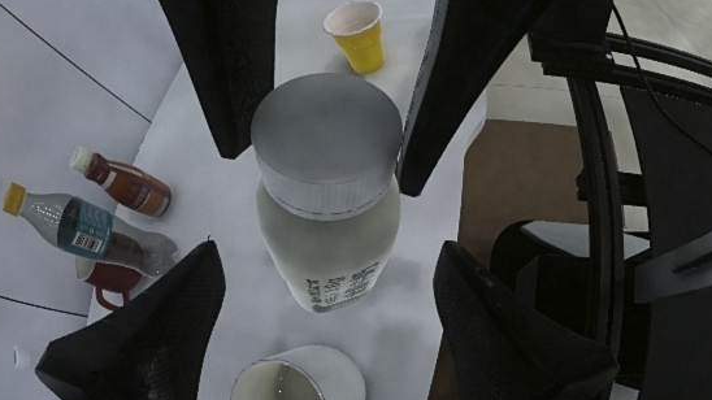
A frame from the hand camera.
<question>Tell me the distance from the viewpoint to the spot at pixel (239,264). Measure in m.</question>
<answer>0.351</answer>
<question>How much do the fingers need to go left or right to get in line with the paper cup located at (352,21)? Measure in m.</question>
<answer>0.025 right</answer>
<question>Ignoring left-right and up-down, how far ahead of the fingers along the gripper's axis is the paper cup located at (352,21)? Measure in m.</question>
<answer>0.349</answer>
<question>For alignment with the spot at pixel (671,273), how should the TCP move across and up or down in its own frame? Measure in m.</question>
<answer>0.267 right, 0.043 down</answer>
<question>how far do my fingers have to go to hit the spot at pixel (577,64), each way
Measure in m.</question>
<answer>0.285 right, 0.082 up, 0.225 forward</answer>
<question>Could you tell me the side and height adjustment to line the gripper up with the spot at pixel (239,264)? Measure in m.</question>
<answer>0.109 left, 0.164 down</answer>
<question>Depth to the brown coffee bottle located at (138,191), please. Measure in m.</question>
<answer>0.373</answer>
<question>Along the gripper's pointing direction, would the spot at pixel (671,273) lie beyond a 0.02 m advance?</question>
<answer>No.</answer>
